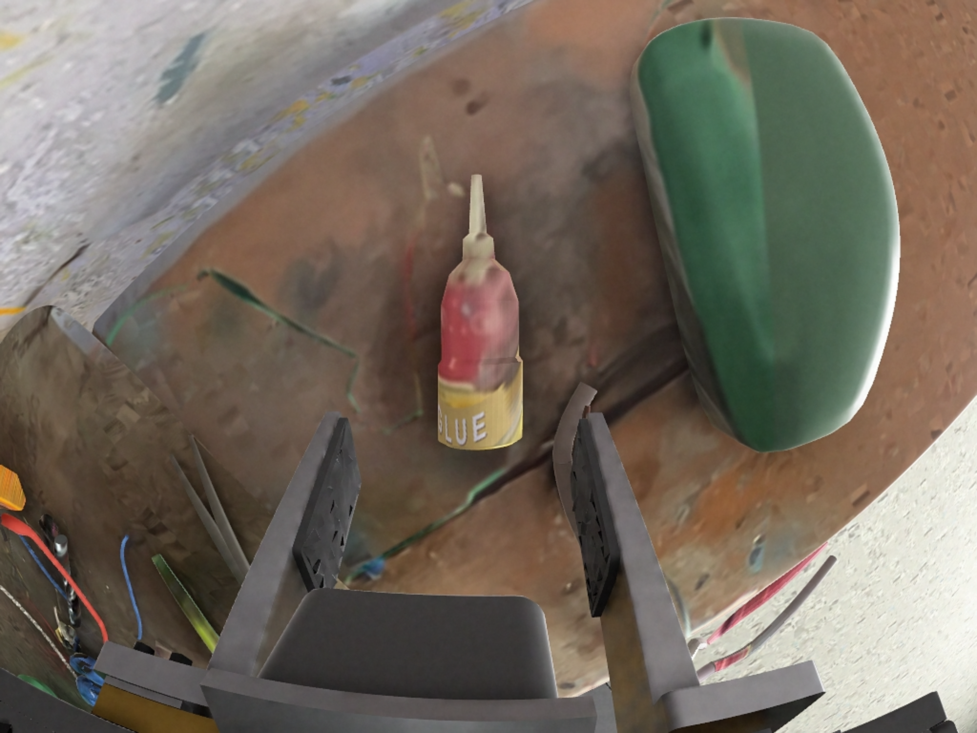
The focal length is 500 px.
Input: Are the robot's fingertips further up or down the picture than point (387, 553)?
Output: In the picture, the robot's fingertips appear further up.
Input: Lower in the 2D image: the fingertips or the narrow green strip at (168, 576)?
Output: In the 2D image, the narrow green strip at (168, 576) appears lower than the fingertips.
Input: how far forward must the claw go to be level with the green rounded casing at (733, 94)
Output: Projected onto the approach axis, the distance from the fingertips to the green rounded casing at (733, 94) comes to 8.1 cm.
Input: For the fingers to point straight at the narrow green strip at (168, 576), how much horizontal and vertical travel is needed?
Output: Lining the jaws up with the narrow green strip at (168, 576) requires a translation of 17.0 cm left and 12.6 cm down.
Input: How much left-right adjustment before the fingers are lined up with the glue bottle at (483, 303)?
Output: The left/right gap between the gripper fingers and the glue bottle at (483, 303) measures 0.5 cm right.
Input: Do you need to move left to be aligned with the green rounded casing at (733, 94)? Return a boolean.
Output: False
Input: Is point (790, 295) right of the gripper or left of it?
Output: To center on point (790, 295), the arm must translate right.
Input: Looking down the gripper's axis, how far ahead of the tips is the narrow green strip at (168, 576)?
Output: The along-axis distance from the fingertips to the narrow green strip at (168, 576) works out to 2.6 cm.
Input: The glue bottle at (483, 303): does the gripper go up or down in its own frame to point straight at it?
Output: For pointing at the glue bottle at (483, 303), the required vertical shift in the gripper's own frame is up.
